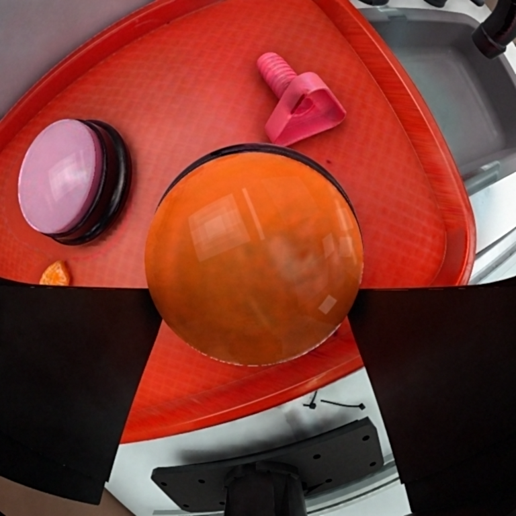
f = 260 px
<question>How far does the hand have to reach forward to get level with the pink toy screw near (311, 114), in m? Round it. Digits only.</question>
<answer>0.09</answer>
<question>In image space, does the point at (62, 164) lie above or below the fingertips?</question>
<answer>above</answer>
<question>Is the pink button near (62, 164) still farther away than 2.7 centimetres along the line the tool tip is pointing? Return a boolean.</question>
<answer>true</answer>
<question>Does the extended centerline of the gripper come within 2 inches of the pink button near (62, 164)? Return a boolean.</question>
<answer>false</answer>
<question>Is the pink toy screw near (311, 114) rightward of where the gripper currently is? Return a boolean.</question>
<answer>true</answer>
